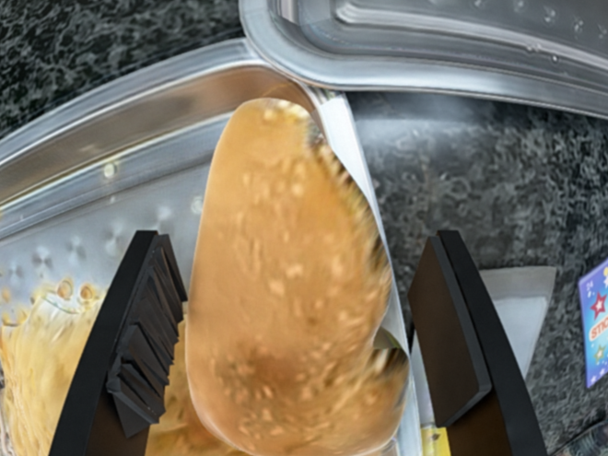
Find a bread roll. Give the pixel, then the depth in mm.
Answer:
[251,298], 91 mm

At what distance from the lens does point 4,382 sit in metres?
0.151

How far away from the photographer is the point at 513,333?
5.97 inches

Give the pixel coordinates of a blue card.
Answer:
[604,309]

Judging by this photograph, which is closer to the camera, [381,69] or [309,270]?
[309,270]

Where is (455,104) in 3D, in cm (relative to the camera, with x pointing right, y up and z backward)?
(6.9, 5.6, -14.3)

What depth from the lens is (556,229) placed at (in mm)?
151

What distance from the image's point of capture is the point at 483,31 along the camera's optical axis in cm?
13.7

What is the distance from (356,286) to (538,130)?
0.135m

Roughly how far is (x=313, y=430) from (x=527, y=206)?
5.54 inches

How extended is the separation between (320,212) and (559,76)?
159mm

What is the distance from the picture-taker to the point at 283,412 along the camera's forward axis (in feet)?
0.297

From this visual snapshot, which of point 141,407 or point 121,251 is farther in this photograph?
point 121,251

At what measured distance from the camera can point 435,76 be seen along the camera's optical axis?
11.3cm

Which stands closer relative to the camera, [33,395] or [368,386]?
[368,386]

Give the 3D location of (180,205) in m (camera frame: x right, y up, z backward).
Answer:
(-0.053, 0.009, -0.143)

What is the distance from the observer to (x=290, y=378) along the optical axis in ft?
0.293

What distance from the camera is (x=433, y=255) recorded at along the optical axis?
0.088 m

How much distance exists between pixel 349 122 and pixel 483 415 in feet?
0.335
